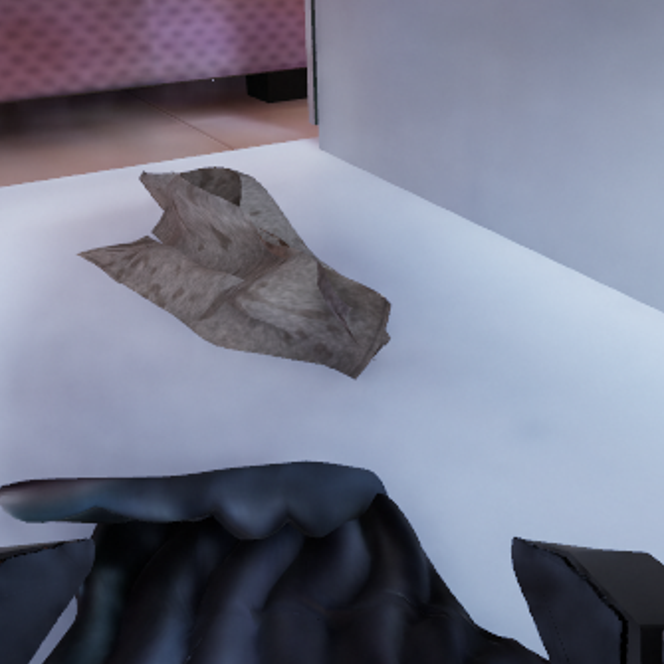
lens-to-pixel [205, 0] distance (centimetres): 100.7
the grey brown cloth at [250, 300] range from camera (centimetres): 32.0
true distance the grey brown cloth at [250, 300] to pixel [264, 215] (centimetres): 6.6
